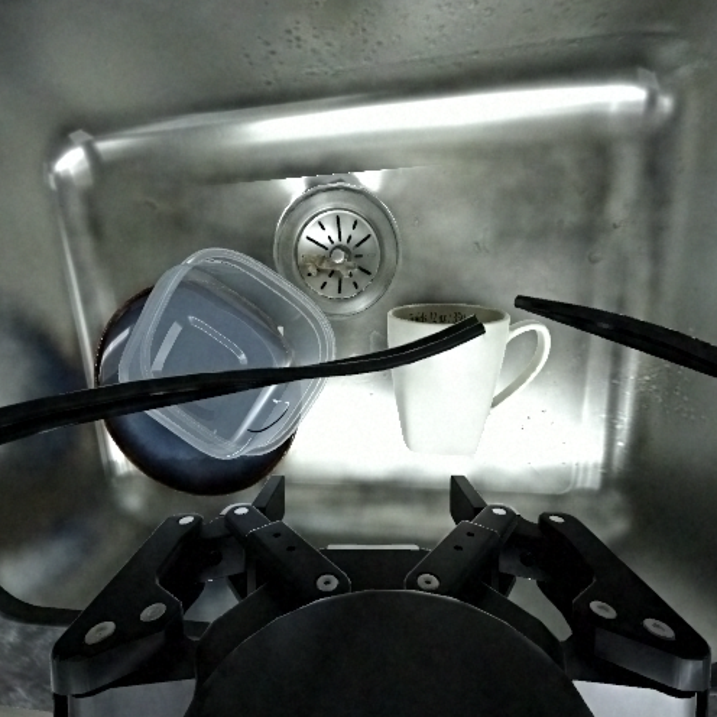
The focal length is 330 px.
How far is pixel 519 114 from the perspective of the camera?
10.39 inches

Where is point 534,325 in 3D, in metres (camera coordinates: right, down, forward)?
(0.132, -0.024, 0.249)

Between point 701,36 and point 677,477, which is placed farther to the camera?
point 677,477

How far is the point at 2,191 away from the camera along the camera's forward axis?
0.275 meters

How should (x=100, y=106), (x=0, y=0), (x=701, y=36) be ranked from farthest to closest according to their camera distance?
(x=100, y=106) → (x=701, y=36) → (x=0, y=0)

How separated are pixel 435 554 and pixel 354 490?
27.3 centimetres

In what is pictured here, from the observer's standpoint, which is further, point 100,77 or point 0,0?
point 100,77

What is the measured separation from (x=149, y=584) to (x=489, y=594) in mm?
90

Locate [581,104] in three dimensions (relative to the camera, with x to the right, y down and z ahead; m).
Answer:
(0.172, -0.195, 0.256)

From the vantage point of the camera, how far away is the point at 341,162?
11.53 inches

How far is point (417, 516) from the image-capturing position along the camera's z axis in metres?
0.336

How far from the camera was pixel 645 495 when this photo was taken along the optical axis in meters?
0.278

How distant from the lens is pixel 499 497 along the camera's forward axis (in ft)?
1.085

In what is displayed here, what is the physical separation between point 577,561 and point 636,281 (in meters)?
0.265

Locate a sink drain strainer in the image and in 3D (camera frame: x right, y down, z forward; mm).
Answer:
[341, 234], at (-16, -123, 330)

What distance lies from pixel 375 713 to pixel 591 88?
0.366 metres

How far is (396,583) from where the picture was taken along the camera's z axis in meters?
0.092

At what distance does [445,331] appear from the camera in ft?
0.365
